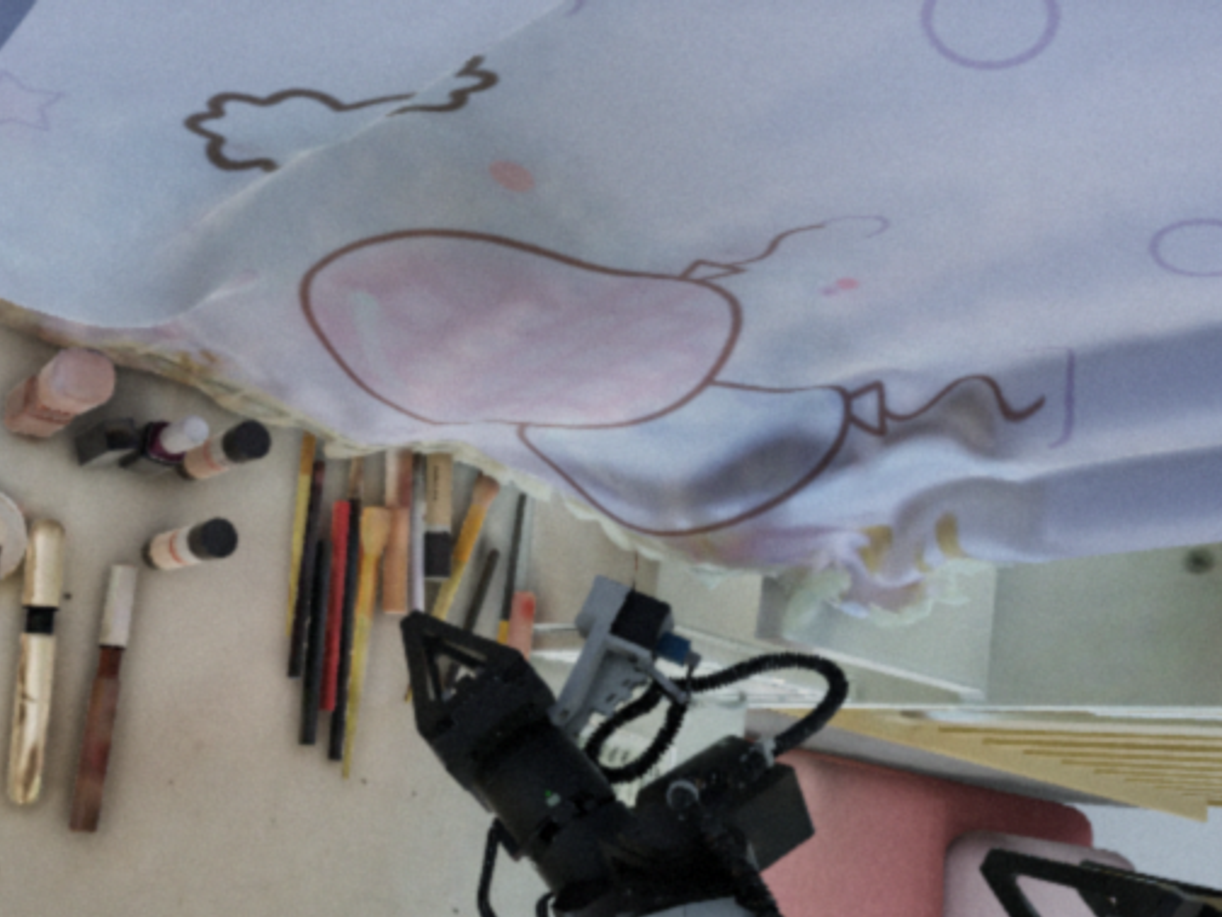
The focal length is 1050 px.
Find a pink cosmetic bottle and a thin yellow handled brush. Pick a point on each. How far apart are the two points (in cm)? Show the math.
Pink cosmetic bottle: at (23, 418), depth ≈ 49.9 cm
Thin yellow handled brush: at (309, 452), depth ≈ 62.0 cm
Offset in the image plane ≈ 11.7 cm
Depth offset = 62.0 - 49.9 = 12.1 cm
Straight-line distance = √(offset in the image plane² + depth offset²) = √(11.7² + 12.1²) = 16.8 cm
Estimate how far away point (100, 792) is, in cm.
52.2
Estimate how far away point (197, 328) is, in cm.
51.3
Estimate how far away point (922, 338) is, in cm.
41.4
